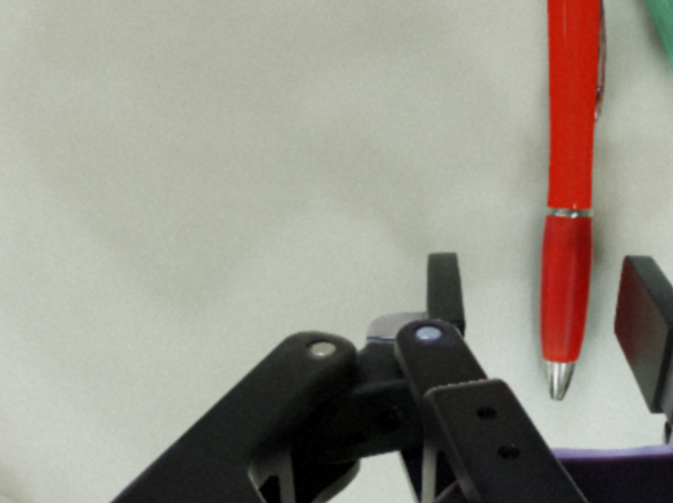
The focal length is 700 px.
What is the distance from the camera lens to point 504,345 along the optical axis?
19.4 centimetres

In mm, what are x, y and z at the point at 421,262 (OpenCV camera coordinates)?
(24, 3, 194)

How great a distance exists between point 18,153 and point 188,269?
68 mm

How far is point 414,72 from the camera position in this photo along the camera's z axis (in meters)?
0.186

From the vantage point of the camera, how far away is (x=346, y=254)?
7.72 inches

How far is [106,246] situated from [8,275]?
1.54 inches

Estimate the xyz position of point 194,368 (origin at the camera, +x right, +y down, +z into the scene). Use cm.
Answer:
(-4.3, 3.6, 20.7)

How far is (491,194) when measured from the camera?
0.188 m

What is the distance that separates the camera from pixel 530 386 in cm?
19.4

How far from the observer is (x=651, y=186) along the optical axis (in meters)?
0.182

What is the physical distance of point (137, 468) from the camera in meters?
0.215

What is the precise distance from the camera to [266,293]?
201 mm

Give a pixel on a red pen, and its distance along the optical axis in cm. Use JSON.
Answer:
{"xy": [585, 30], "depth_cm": 16.6}

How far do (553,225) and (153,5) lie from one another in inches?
5.15
